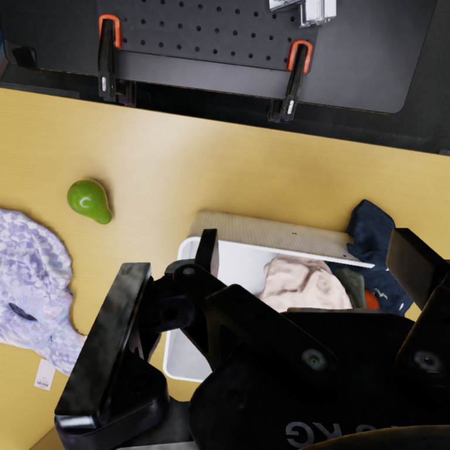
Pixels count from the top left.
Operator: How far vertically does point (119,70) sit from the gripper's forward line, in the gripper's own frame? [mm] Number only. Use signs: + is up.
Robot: 95
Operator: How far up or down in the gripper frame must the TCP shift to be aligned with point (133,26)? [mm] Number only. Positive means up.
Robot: 149
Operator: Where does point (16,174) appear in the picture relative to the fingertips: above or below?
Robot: above
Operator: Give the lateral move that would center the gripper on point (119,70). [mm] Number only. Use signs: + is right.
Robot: -217
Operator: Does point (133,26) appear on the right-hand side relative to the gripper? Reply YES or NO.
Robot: NO
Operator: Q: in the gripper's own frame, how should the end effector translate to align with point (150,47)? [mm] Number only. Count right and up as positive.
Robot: (-166, 122)
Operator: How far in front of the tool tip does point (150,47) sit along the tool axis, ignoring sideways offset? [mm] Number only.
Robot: 337
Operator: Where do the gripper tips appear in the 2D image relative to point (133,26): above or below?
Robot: below
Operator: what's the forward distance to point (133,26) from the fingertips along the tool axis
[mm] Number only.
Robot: 338
